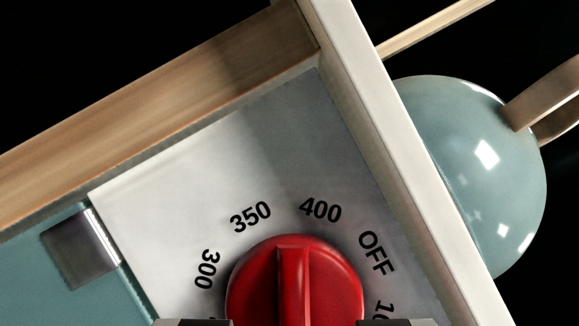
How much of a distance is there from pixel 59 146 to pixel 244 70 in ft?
0.18

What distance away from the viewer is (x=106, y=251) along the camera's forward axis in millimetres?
126

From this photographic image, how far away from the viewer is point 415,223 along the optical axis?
0.12 m

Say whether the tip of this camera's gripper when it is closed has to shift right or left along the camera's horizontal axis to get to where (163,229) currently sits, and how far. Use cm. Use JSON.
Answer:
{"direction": "left", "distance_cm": 3.7}

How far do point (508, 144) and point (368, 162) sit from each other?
91 millimetres

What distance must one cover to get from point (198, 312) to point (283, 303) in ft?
0.11

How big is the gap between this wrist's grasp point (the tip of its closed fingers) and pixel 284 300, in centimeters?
2.0

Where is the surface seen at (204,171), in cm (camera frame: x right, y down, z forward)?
(-2.4, 0.2, 12.5)

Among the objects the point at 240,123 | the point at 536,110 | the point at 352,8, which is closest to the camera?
the point at 352,8

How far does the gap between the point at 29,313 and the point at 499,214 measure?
0.19m

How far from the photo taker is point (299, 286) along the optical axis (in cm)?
10.9

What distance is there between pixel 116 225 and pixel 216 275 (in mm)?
32

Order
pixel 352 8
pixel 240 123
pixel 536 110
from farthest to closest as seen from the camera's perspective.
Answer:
pixel 536 110 > pixel 240 123 > pixel 352 8

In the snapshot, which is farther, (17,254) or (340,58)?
(17,254)

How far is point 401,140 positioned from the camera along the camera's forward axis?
10.3 centimetres

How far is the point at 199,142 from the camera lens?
0.406 ft

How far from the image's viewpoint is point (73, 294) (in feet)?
0.42

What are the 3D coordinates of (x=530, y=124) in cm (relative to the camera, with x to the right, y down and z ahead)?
(11.7, -1.9, 21.5)

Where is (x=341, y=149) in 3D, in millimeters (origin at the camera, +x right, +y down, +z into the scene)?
(14, -4, 123)

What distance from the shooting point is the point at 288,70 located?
0.12 m

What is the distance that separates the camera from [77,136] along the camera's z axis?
0.12m

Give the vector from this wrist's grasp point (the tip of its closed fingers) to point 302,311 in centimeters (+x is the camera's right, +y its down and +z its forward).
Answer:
(0.2, -0.1, 1.9)

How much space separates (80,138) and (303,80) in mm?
64

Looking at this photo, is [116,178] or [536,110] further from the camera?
[536,110]

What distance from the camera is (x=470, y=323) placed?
0.12 metres

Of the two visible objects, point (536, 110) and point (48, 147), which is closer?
point (48, 147)
